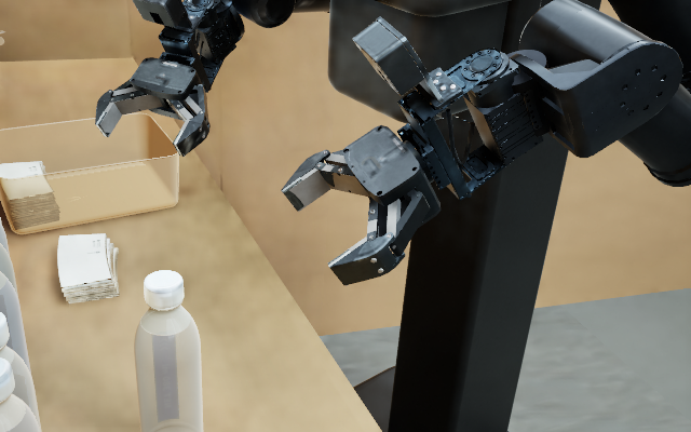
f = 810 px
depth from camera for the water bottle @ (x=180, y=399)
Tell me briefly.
It's 0.71 m away.
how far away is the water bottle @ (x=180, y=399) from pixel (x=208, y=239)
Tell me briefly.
About 0.44 m, straight-line.
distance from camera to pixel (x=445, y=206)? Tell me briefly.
Roughly 1.22 m.
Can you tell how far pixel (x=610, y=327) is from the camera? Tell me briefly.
Maybe 2.39 m.
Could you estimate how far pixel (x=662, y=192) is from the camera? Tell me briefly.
2.36 m, roughly.
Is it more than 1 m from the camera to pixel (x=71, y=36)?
yes
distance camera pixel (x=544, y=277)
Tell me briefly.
It's about 2.40 m away.
